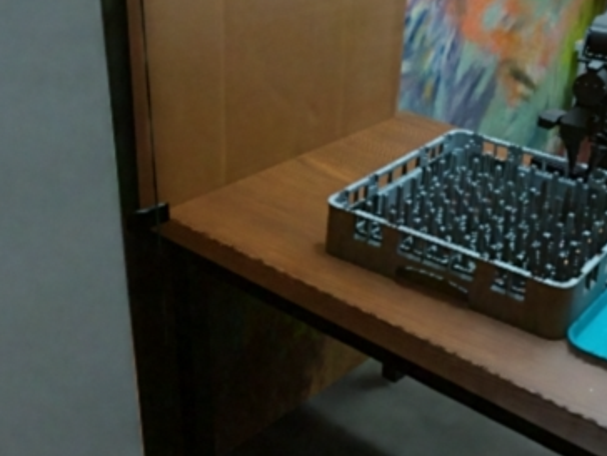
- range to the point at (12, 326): 5.8 feet
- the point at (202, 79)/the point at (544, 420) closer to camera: the point at (544, 420)
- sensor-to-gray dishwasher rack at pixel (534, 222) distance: 5.5 feet
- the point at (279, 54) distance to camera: 6.5 feet
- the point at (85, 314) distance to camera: 6.1 feet
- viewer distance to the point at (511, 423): 4.4 feet
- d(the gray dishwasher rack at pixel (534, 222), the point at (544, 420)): 1.6 feet
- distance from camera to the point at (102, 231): 6.0 feet
